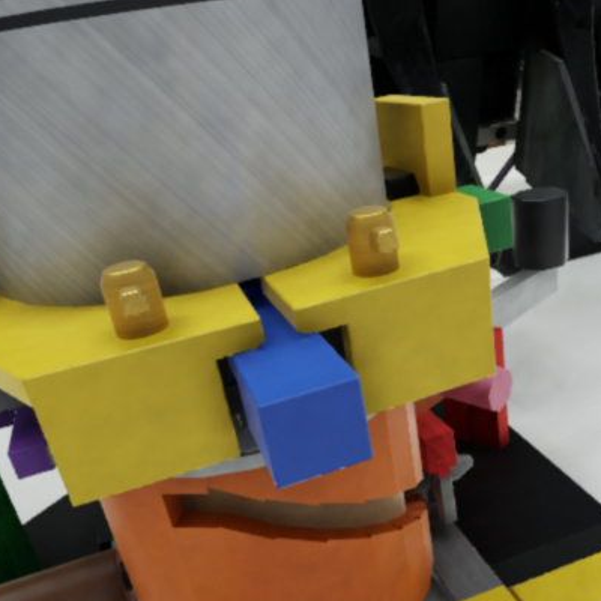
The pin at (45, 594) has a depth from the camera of 172 millimetres.
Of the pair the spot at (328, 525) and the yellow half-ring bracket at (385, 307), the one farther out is the spot at (328, 525).
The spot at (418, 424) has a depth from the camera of 195 millimetres.
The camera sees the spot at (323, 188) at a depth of 127 millimetres.
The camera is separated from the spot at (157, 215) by 117 millimetres.
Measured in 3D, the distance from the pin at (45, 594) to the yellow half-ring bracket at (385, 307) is 121 millimetres.
